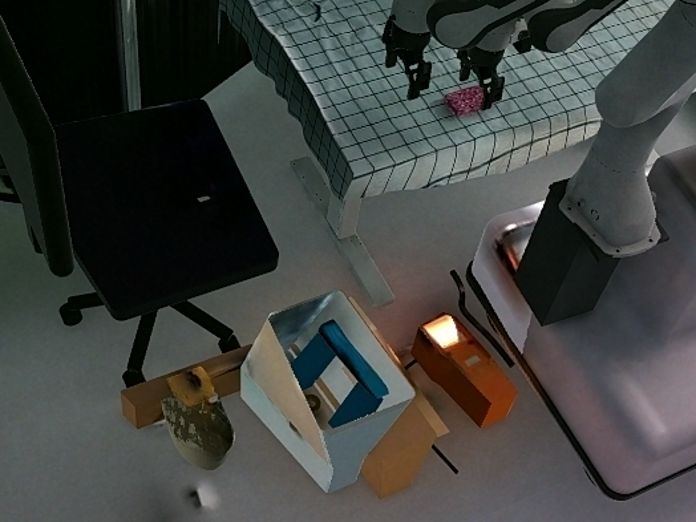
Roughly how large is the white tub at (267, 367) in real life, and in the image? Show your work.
Physical size ≈ 38.1 cm
Edge pixels: (267, 316), (378, 441)
Size in the image = √((378 - 267)² + (441 - 316)²) = 167 px
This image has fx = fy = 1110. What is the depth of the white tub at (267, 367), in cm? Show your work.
Distance from the camera = focal length · physical size / size in the image = 1110 · 38.1 / 167 = 253.2 cm
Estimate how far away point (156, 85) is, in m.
3.001
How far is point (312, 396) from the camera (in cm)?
262.1
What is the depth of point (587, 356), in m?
2.503
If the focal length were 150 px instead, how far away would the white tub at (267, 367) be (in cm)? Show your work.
Distance from the camera = focal length · physical size / size in the image = 150 · 38.1 / 167 = 34.2 cm
